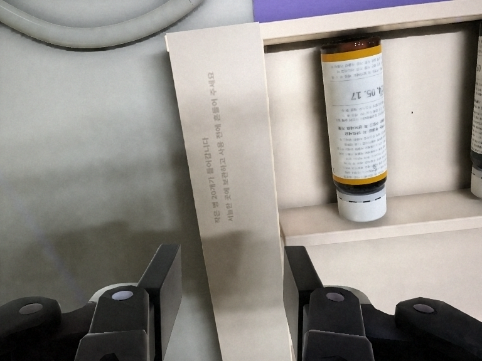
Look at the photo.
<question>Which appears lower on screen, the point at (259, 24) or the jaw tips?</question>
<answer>The jaw tips are lower in the shot.</answer>
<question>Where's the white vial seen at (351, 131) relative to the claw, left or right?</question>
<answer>Right, no doubt.</answer>
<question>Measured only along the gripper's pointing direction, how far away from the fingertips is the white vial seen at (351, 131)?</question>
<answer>The white vial seen at (351, 131) is 0.032 m ahead.</answer>
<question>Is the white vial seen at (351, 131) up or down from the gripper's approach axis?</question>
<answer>In gripper coordinates, the vertical direction toward the white vial seen at (351, 131) is up.</answer>
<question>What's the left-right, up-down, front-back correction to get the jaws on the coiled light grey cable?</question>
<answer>The fingertips need to go 0.032 m to the left, 0.093 m up and 0.039 m forward.</answer>
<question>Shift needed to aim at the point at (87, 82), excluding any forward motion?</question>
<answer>About 0.067 m to the left and 0.068 m up.</answer>
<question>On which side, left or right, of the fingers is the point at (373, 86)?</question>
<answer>From what I can see, right.</answer>
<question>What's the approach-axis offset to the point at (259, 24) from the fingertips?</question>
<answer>Still 0.021 m.</answer>
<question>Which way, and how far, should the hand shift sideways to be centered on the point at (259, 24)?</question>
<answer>It comes to 0.009 m to the right.</answer>
